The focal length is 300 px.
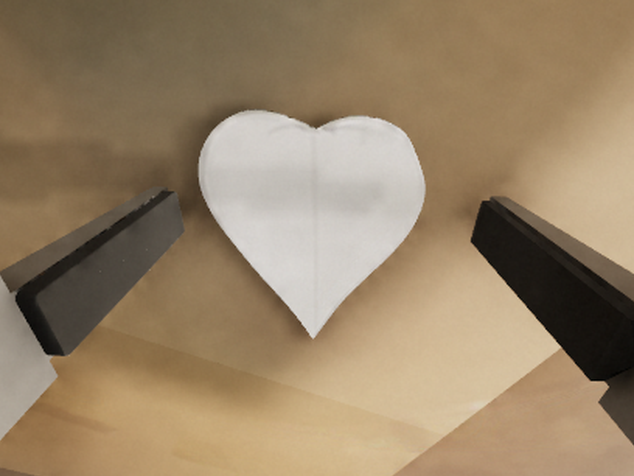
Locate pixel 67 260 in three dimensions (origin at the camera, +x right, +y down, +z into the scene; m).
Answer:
(-0.041, 0.004, 0.050)

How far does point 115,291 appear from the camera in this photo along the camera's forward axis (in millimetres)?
58

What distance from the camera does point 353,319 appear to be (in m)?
0.115

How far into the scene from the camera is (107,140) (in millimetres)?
84

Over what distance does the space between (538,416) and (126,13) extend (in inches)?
8.62

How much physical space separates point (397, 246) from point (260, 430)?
12.6 centimetres

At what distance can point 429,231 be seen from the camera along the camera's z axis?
95mm

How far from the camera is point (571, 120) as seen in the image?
7.8cm

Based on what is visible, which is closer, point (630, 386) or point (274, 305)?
point (630, 386)

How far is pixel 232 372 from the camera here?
5.22 inches

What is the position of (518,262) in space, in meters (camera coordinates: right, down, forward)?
(0.042, 0.005, 0.064)

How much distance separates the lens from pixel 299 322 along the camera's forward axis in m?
0.116

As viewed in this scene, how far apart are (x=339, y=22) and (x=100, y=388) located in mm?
176

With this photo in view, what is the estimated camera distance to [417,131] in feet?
0.264

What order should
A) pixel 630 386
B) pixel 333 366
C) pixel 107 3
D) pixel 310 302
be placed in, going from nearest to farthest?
pixel 630 386
pixel 107 3
pixel 310 302
pixel 333 366

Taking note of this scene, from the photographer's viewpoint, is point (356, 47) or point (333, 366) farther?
point (333, 366)

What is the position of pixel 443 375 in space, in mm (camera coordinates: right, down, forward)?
(54, 59, 129)

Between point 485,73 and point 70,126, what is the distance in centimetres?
10.8

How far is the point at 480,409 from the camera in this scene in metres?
0.146

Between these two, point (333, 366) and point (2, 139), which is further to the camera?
point (333, 366)

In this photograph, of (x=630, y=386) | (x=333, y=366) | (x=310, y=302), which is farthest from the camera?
(x=333, y=366)

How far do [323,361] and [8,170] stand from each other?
0.409 feet

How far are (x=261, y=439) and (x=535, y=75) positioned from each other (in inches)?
7.41
